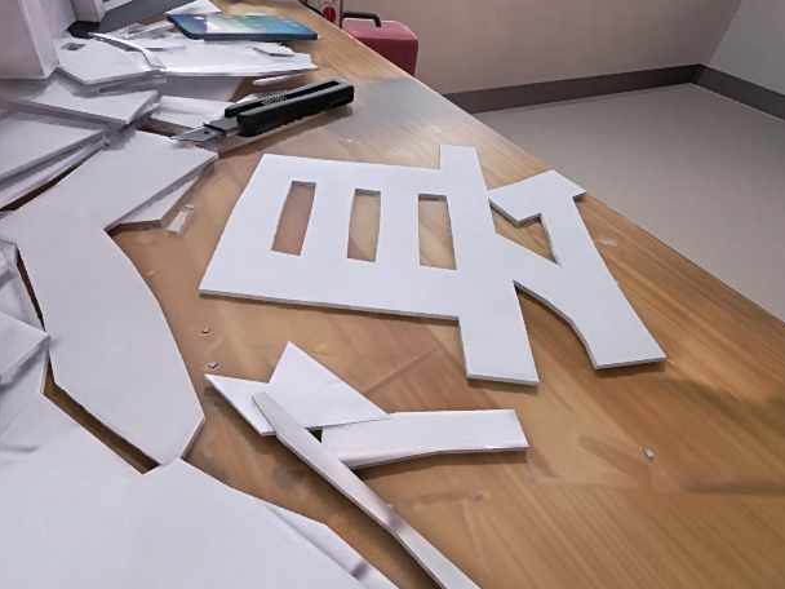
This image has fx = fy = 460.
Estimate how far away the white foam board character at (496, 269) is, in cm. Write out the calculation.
True span: about 26.6 cm
Edges: (244, 190), (636, 313)
Apparent span = sqrt((636 - 244)^2 + (313 - 190)^2) = 411 px
Distance = focal length * true span / apparent span = 460 * 26.6 / 411 = 29.8 cm
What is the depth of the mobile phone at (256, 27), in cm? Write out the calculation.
True span: about 16.4 cm
Edges: (174, 27), (308, 27)
Apparent span = 308 - 174 = 134 px
Distance = focal length * true span / apparent span = 460 * 16.4 / 134 = 56.3 cm
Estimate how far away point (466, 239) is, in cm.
30.8
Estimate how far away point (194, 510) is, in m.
0.165
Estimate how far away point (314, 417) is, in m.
0.201
